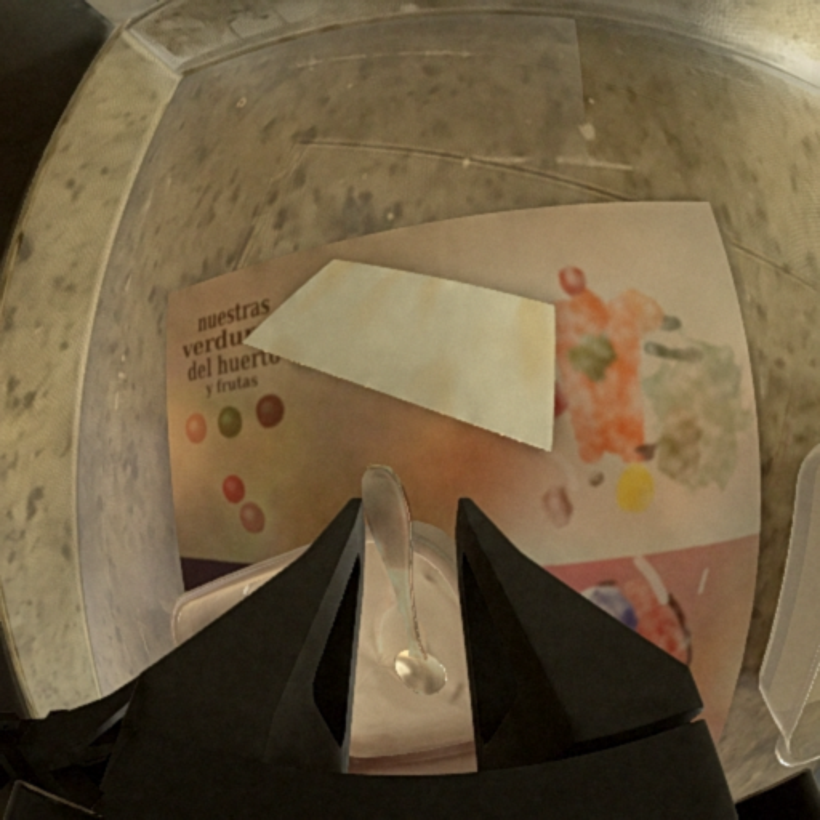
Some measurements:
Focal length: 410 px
[request] Give me the range from the camera to the flat pale slab. Measure in cm.
[reply] About 16.6 cm from the camera.
[request] I'd like to know the width of the flat pale slab. Measure in cm.
[reply] About 5.3 cm across.
[request] Distance, the flat pale slab seen at (434, 345) to the metal spoon seen at (386, 489) in cm?
[reply] The distance is about 8.0 cm.
